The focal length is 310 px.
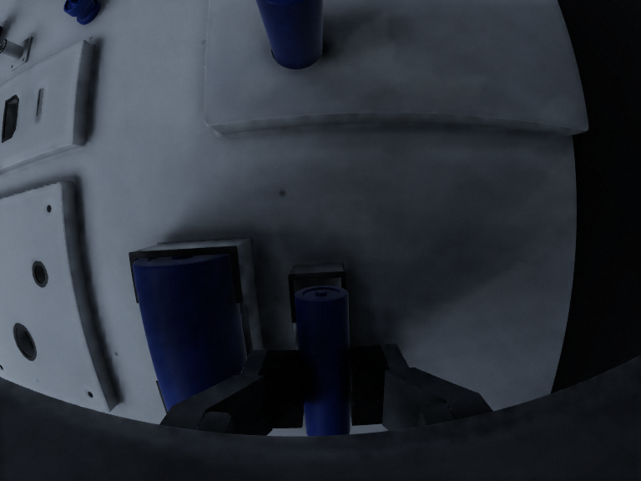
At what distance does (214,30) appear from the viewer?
8.6 centimetres

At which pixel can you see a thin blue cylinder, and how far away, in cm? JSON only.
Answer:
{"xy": [314, 334], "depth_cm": 7.8}

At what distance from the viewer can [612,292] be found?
12.0 cm

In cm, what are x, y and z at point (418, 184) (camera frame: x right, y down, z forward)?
(3.5, -2.0, 10.7)

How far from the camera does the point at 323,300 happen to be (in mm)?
78

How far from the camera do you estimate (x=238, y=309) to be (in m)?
0.095

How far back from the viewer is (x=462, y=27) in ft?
0.282

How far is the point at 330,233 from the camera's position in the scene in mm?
109

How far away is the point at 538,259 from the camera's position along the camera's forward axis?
11.1 cm

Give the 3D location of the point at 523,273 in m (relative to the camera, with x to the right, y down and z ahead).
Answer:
(0.086, 0.014, 0.111)

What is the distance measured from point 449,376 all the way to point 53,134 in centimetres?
20.2

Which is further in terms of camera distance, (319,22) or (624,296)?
(624,296)

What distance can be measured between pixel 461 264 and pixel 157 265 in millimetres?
105

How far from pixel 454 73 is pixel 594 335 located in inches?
6.32

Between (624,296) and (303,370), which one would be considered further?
(624,296)

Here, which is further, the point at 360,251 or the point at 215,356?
the point at 360,251

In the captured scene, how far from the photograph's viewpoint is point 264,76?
0.089 metres

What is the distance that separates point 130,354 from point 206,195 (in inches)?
3.19
